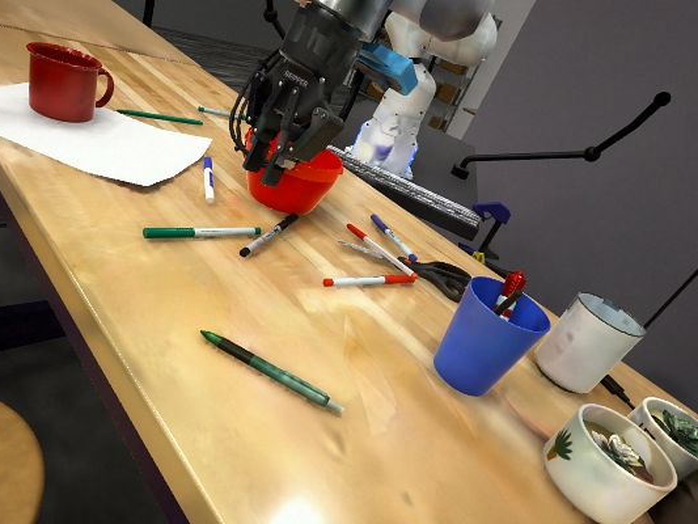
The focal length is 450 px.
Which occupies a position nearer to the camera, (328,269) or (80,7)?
(328,269)

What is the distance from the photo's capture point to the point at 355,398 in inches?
15.11

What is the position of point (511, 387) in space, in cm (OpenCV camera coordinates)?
(17.1, 13.3, 49.1)

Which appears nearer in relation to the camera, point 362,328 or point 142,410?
point 142,410

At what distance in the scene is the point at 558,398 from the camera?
50.8 cm

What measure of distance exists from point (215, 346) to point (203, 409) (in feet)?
0.213

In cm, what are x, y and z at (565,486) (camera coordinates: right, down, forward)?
(17.6, 18.4, 38.2)

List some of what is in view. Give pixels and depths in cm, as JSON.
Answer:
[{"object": "dark red mug", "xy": [49, 80], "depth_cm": 56.4}, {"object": "white paper", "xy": [117, 142], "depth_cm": 61.4}, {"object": "blue cup", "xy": [491, 338], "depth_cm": 40.8}, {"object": "white mug", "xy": [565, 362], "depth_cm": 51.0}, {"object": "marker", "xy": [220, 231], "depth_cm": 50.9}, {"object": "white plant pot", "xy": [580, 465], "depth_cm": 37.3}]

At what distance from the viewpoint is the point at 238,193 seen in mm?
631

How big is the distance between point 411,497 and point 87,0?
168.6 centimetres

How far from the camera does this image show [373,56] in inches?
18.88

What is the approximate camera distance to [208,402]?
0.321 metres

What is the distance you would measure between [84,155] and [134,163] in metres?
0.058

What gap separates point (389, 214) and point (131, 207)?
435 millimetres

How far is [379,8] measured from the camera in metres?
0.428

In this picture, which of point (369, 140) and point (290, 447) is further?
point (369, 140)

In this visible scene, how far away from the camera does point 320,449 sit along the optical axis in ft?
1.070

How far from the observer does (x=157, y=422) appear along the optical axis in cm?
29.4
